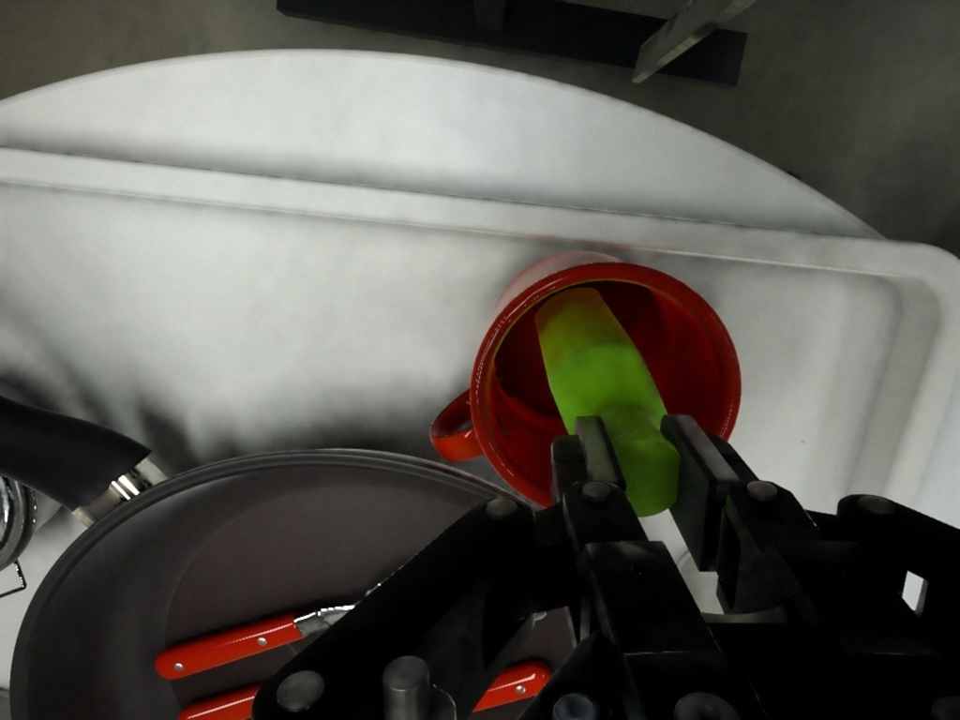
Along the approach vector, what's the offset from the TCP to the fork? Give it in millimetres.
105 mm.
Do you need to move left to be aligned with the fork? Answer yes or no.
Yes.
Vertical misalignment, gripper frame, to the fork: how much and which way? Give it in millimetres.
Down: 153 mm.
